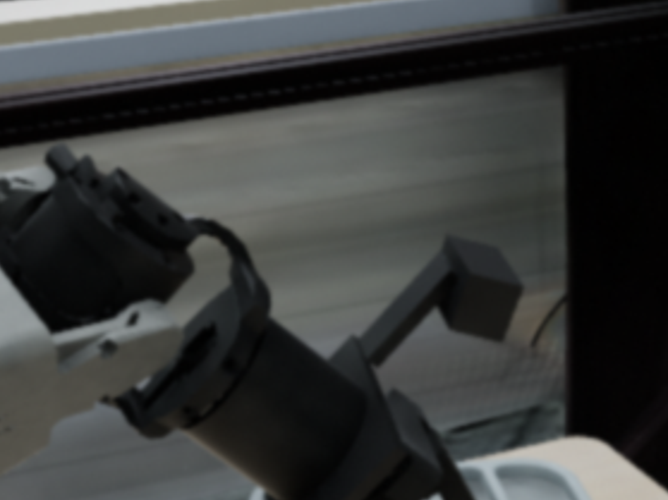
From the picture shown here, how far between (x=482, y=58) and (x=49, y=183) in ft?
3.60

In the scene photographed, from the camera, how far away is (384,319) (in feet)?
2.03

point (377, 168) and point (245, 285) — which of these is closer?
point (245, 285)

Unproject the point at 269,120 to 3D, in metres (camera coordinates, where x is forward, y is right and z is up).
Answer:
(1.824, -0.075, 0.150)

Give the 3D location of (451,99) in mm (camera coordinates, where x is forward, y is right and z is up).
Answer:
(1902, 141, 181)

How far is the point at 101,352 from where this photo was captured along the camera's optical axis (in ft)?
1.80

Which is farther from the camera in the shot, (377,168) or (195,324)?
(377,168)

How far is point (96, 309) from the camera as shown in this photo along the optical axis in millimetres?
566

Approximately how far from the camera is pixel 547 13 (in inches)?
74.96

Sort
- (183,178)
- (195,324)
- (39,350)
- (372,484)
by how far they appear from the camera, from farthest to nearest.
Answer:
(183,178), (195,324), (372,484), (39,350)

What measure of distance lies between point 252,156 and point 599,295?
18.40 inches

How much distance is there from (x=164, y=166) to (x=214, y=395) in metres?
1.23

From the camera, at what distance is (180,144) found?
1.79 meters

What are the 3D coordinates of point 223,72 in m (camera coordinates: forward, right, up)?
(1.542, -0.108, 0.173)

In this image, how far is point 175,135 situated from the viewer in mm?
1788

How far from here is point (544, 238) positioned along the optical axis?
2.02 meters

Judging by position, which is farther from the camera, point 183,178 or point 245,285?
point 183,178

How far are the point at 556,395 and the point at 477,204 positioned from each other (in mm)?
317

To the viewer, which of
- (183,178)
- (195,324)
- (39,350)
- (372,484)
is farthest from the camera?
(183,178)

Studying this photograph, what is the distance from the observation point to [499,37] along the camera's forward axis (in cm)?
164.6

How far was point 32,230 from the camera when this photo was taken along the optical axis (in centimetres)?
57.2

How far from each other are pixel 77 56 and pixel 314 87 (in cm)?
29.6
